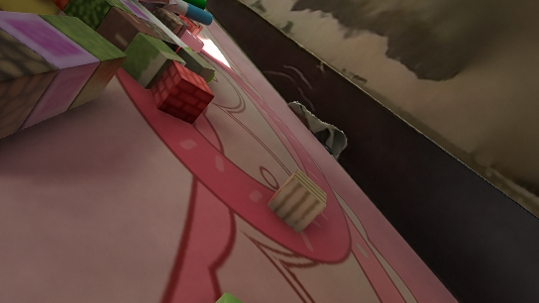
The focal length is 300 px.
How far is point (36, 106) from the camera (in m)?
0.073
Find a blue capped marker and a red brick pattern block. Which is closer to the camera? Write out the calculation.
Blue capped marker: pixel (189, 9), depth ≈ 31.1 cm
Red brick pattern block: pixel (179, 86), depth ≈ 14.0 cm
Compare the depths: 14.0 < 31.1
Answer: red brick pattern block
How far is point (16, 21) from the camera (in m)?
0.073
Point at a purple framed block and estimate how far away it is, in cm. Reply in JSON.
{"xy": [55, 50], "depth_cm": 7.5}
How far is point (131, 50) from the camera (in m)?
0.148
